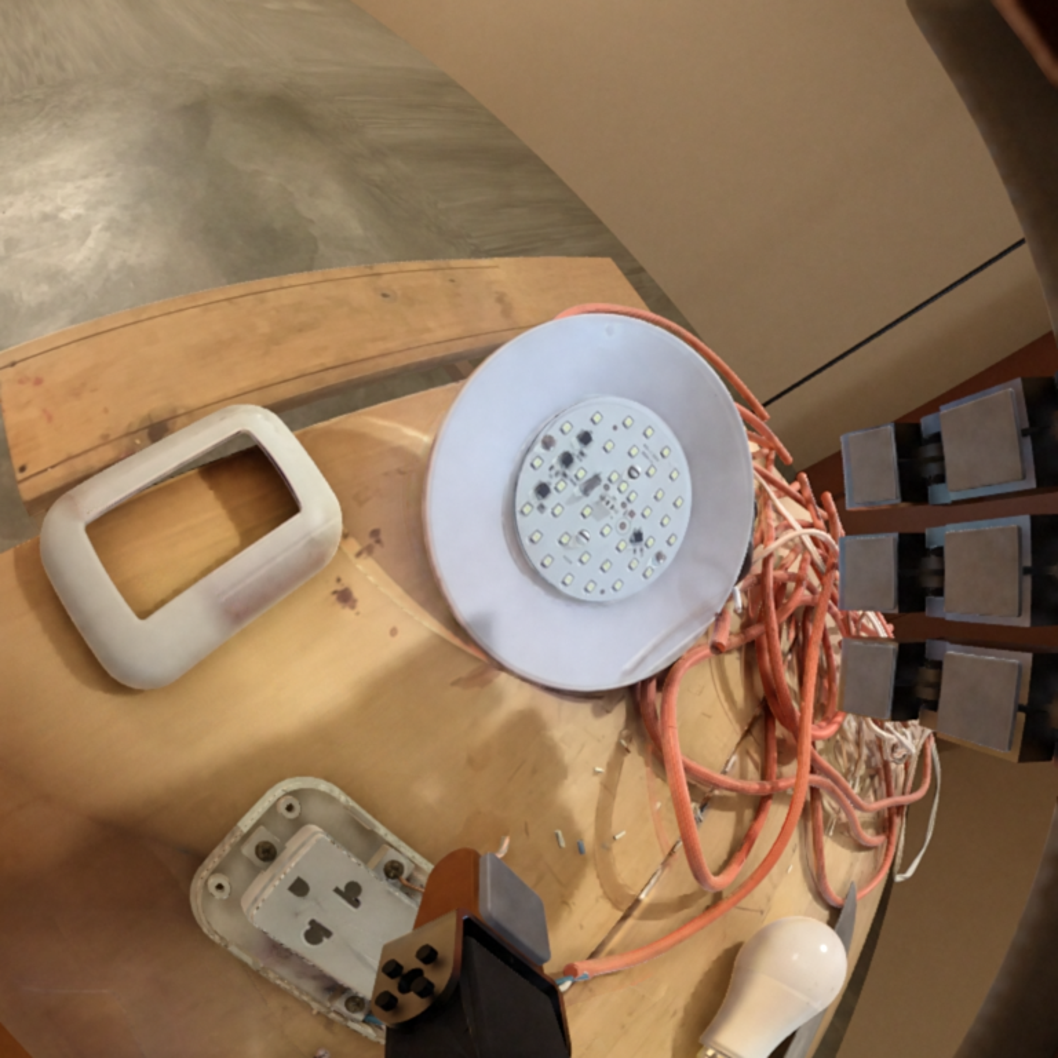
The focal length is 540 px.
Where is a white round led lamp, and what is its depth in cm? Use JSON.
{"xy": [588, 559], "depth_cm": 21.8}
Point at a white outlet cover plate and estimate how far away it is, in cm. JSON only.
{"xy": [219, 597], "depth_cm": 13.9}
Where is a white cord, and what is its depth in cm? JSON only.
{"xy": [897, 750], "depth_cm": 32.9}
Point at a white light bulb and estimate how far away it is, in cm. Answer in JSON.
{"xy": [756, 998], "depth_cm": 16.8}
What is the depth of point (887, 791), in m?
0.335
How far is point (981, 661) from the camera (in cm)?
11.7
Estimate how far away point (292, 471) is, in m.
0.165
